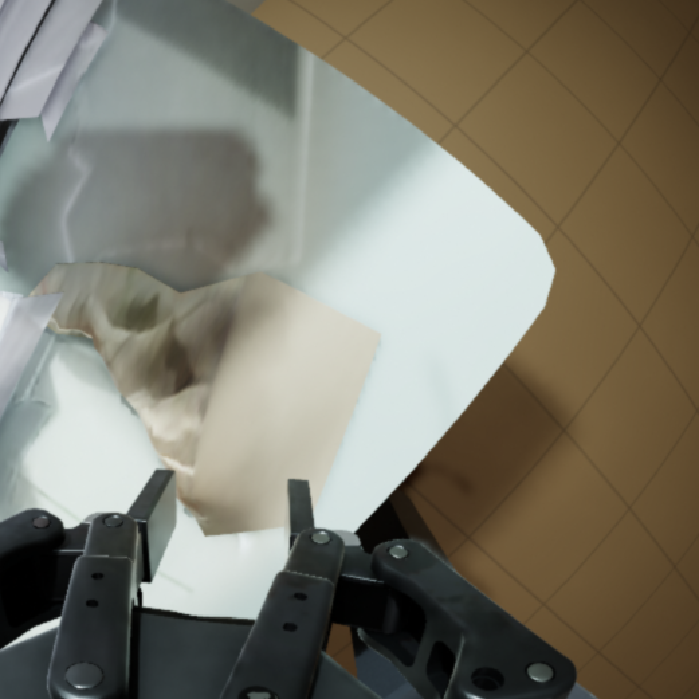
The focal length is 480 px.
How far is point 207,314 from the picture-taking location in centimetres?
29.4

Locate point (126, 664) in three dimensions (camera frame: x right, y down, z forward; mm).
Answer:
(-32, 49, 57)

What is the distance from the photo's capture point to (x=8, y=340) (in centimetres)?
25.6

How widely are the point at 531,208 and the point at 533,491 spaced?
2.252ft

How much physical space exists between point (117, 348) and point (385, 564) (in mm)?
248

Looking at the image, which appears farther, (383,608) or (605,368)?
(605,368)

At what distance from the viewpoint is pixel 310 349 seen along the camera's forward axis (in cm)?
30.2

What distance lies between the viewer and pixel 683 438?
1.160 metres

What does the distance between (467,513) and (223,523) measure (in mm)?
921

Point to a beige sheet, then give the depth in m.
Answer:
(218, 409), 0.294 m

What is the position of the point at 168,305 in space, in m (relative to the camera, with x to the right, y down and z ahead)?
(-0.115, -0.028, 0.291)

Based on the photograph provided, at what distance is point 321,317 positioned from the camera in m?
0.302

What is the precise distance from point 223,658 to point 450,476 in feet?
3.541

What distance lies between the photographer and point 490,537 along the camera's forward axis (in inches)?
43.57

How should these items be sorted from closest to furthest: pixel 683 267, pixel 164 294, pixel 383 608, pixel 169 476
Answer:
1. pixel 383 608
2. pixel 169 476
3. pixel 164 294
4. pixel 683 267

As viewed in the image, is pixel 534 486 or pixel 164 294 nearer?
pixel 164 294

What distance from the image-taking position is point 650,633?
1190 mm

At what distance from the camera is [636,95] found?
43.77 inches
